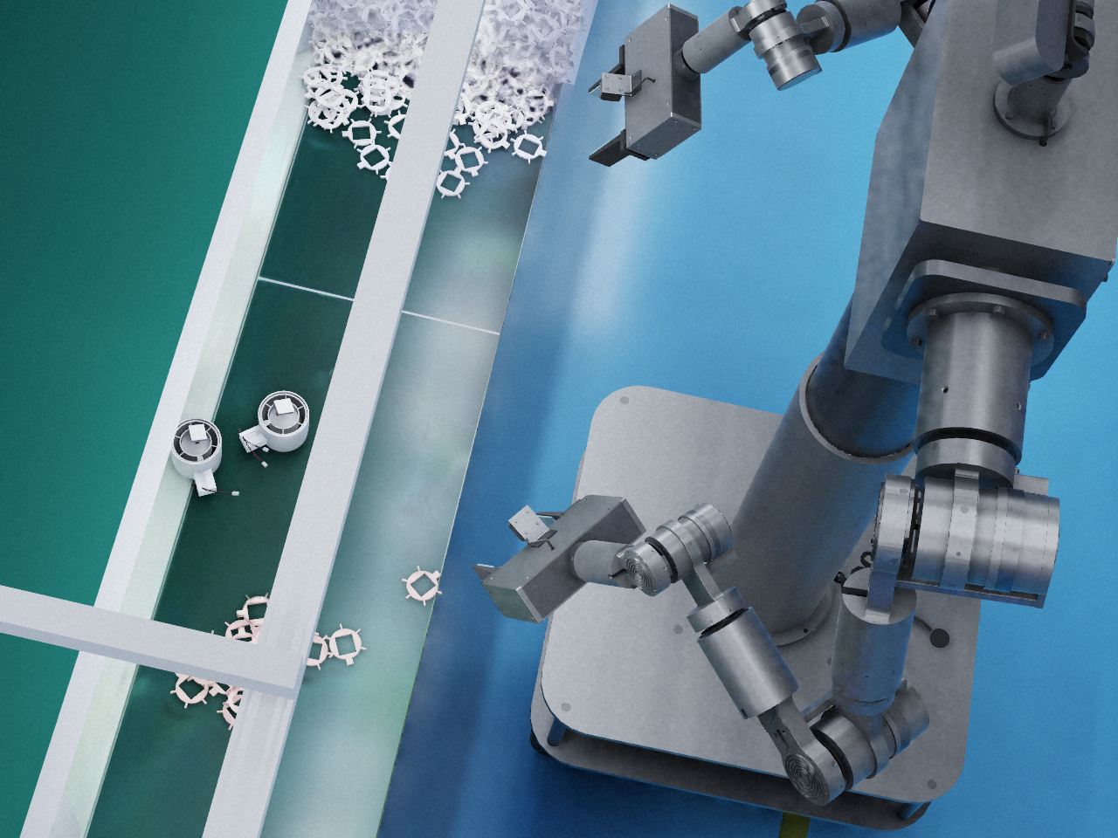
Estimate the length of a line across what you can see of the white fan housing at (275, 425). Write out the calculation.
Actual size ≈ 6.9 cm
Edges: (258, 411), (299, 446)
Size in pixels = √((299 - 258)² + (446 - 411)²) = 54 px
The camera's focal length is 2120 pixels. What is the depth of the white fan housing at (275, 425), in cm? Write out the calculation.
Depth = focal length × actual size / size in pixels = 2120 × 6.9 / 54 = 270.9 cm
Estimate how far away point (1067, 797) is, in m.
3.33
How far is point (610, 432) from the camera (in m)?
3.06
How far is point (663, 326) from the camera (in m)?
3.61
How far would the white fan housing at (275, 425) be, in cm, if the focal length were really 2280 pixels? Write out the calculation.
Depth = focal length × actual size / size in pixels = 2280 × 6.9 / 54 = 291.3 cm
